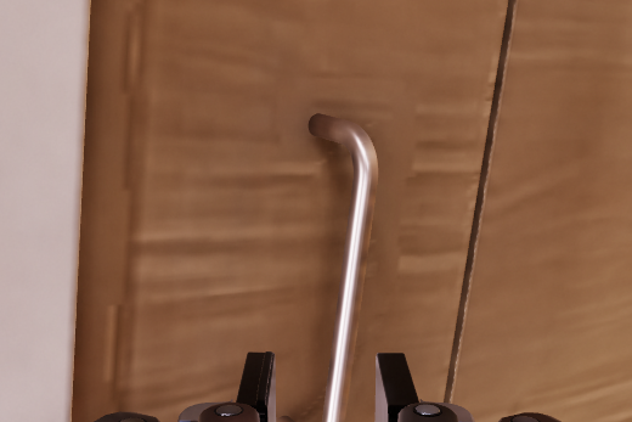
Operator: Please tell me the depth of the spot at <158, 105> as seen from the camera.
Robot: The range from the camera to the spot at <158, 105> is 21.2cm.
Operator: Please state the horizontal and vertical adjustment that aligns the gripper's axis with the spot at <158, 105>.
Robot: Aiming the tool tip at the spot at <158, 105> without moving forward requires 4.5cm to the left and 7.2cm up.
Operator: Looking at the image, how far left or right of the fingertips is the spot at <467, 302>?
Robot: The TCP must translate sideways to align with the spot at <467, 302>, by 5.5cm to the right.
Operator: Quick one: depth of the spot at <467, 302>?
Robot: Looking through the camera, the spot at <467, 302> is about 30.2cm away.
